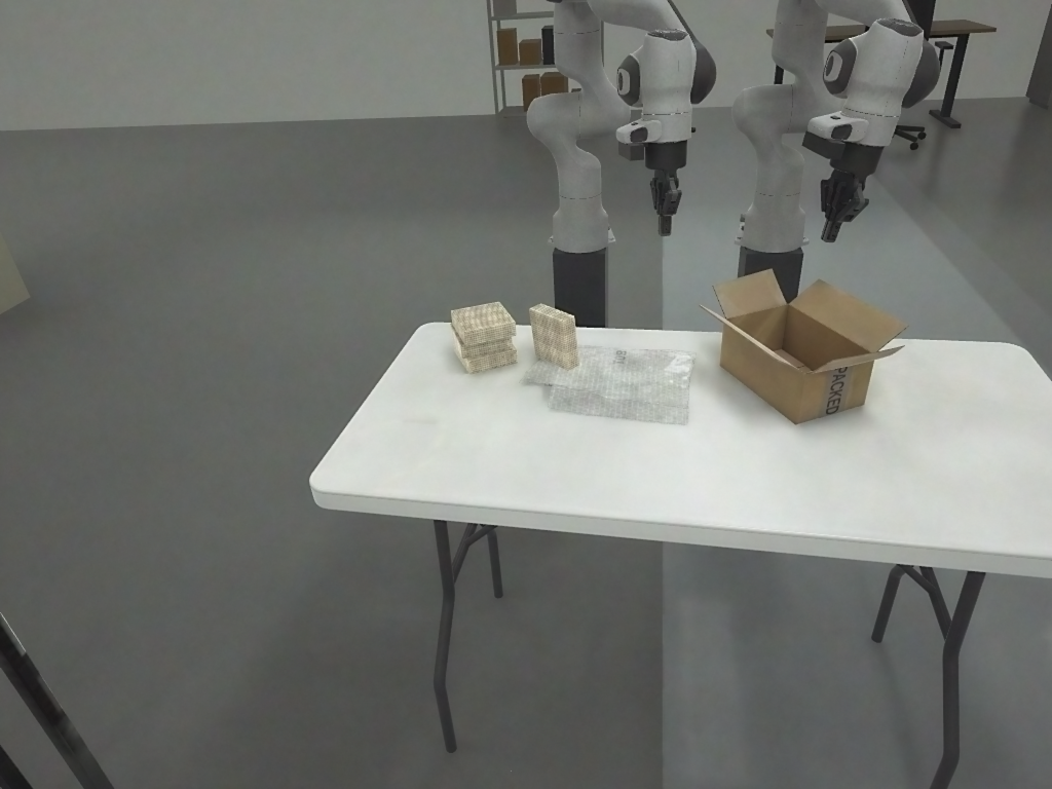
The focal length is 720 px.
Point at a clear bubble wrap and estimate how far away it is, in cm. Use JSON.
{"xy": [654, 378], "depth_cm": 132.0}
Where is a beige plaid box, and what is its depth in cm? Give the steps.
Position in the image: (491, 324)
Edges: (456, 328), (512, 317)
Size in the image = sqrt((512 - 456)^2 + (328 - 317)^2) = 57 px
Real size: about 11.0 cm
Distance = focal length * real size / size in the image = 720 * 11.0 / 57 = 138.9 cm
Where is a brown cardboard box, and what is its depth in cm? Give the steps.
Position in the image: (787, 367)
Edges: (718, 283), (868, 386)
Size in the image = sqrt((868 - 718)^2 + (386 - 283)^2) = 182 px
Real size: about 31.7 cm
Distance = focal length * real size / size in the image = 720 * 31.7 / 182 = 125.4 cm
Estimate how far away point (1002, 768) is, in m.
1.45
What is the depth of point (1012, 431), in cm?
113.7
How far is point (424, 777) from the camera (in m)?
1.51
